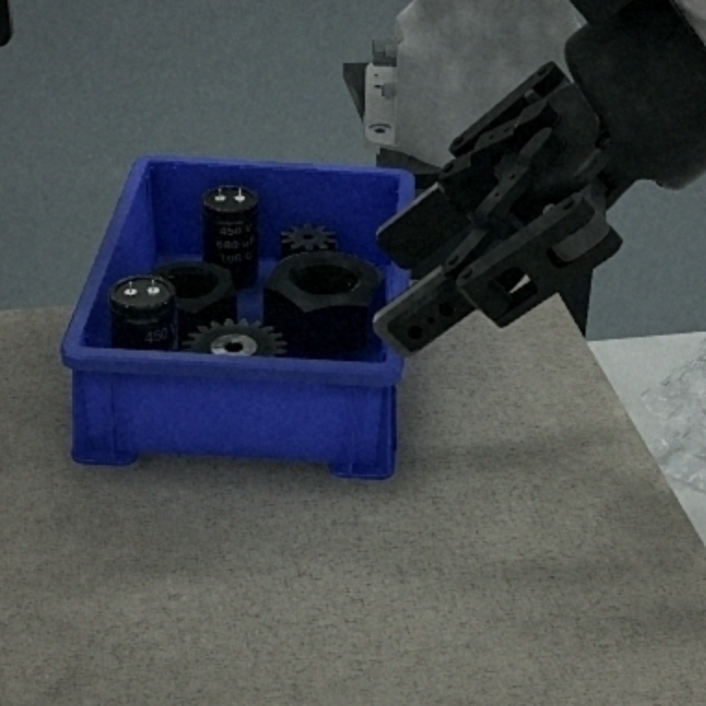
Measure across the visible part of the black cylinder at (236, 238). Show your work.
Real span ≈ 3.0 cm
Endpoints: (201, 238), (259, 238)
Span in pixels = 259 − 201 = 58 px
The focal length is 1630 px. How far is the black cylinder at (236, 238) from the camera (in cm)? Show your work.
Distance = focal length × real span ÷ span in pixels = 1630 × 3.0 ÷ 58 = 84.3 cm
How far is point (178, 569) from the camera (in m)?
0.670
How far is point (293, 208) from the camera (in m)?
0.874
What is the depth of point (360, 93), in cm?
127.0
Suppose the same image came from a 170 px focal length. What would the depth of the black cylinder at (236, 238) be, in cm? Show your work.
Distance = focal length × real span ÷ span in pixels = 170 × 3.0 ÷ 58 = 8.8 cm
